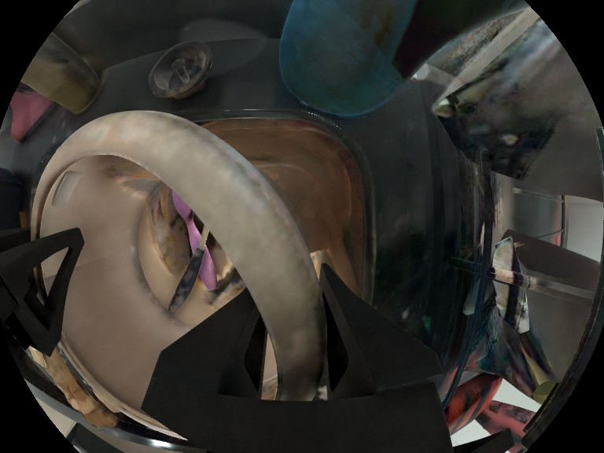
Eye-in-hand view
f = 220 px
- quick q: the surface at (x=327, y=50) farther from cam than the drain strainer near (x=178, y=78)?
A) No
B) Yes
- A
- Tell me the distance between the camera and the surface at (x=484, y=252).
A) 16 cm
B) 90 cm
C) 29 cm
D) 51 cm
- A
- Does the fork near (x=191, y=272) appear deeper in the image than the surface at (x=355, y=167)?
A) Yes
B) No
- B
